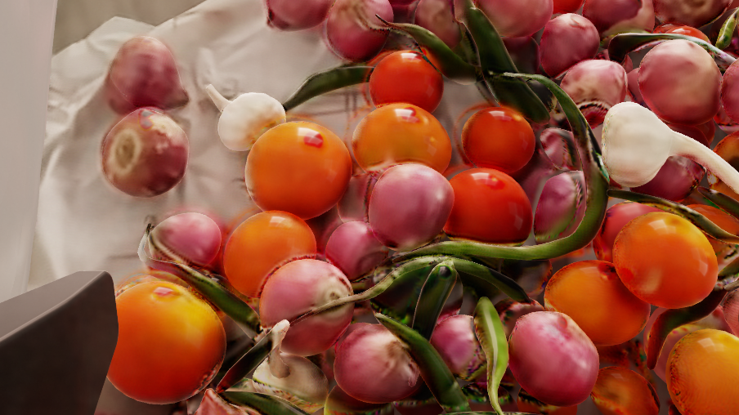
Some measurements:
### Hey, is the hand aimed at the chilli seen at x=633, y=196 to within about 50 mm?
no

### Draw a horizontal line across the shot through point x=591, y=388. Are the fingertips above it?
Yes.

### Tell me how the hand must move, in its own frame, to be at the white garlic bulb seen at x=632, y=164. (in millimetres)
The fingertips will meet the white garlic bulb seen at x=632, y=164 after a gripper-frame move of 102 mm right, 57 mm down and 229 mm forward.

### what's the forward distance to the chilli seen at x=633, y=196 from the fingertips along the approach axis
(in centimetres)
That'd be 24.0 cm.

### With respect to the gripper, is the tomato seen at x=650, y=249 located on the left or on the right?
For the tomato seen at x=650, y=249, it's right.

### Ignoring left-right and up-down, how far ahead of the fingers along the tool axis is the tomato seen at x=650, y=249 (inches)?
That'd be 8.1 in.

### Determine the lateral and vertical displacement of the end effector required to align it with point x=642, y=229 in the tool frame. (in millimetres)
The alignment correction needed for point x=642, y=229 in the gripper's frame is 105 mm right and 83 mm down.

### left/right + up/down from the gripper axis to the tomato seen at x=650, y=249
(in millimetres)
Shift 105 mm right and 88 mm down.

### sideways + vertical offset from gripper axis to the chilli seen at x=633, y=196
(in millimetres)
It's 107 mm right and 77 mm down in the gripper's frame.

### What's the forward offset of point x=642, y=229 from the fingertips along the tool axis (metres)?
I'd say 0.216 m.

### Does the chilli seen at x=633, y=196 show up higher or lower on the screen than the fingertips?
The chilli seen at x=633, y=196 is higher in the 2D image.

